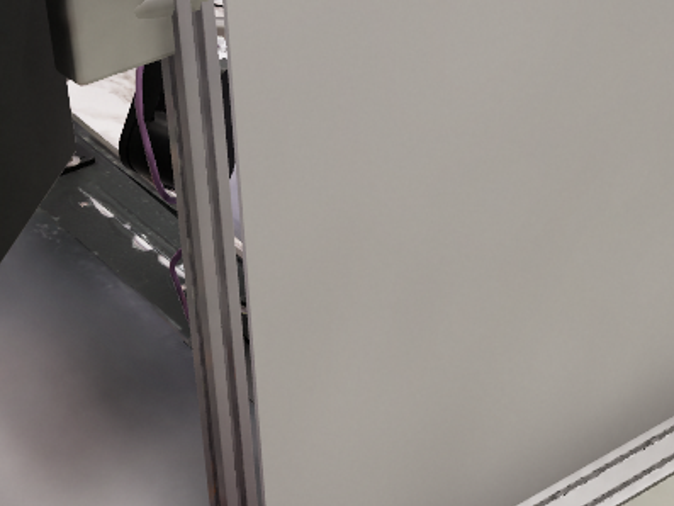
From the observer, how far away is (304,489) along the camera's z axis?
1.321 meters

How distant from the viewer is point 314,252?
1.204m

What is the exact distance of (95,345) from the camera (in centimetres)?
173.1

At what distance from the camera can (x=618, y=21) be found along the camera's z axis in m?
1.308

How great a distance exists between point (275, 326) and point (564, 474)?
1.558 ft

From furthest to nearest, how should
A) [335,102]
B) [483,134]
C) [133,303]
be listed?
[133,303] → [483,134] → [335,102]

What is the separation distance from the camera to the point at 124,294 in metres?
1.814

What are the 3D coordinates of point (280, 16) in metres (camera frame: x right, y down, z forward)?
(-0.039, -0.164, 1.083)

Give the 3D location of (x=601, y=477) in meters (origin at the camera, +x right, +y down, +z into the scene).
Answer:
(0.260, 0.221, 1.520)

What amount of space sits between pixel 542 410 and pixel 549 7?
1.384ft

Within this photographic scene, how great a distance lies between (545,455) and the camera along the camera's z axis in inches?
60.05

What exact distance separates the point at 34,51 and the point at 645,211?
667 millimetres

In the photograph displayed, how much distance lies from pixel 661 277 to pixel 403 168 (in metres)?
0.402

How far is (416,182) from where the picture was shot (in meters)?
1.241

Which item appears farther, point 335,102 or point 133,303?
point 133,303

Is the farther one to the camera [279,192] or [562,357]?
[562,357]

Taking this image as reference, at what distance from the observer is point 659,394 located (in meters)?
1.607

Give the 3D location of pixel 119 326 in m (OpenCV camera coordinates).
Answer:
(-0.247, 0.084, 1.760)

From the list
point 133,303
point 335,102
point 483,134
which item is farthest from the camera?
point 133,303

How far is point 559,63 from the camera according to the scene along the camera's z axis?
1.285 metres

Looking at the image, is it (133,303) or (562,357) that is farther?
(133,303)

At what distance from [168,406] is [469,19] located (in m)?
0.621

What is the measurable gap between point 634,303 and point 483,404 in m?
0.195
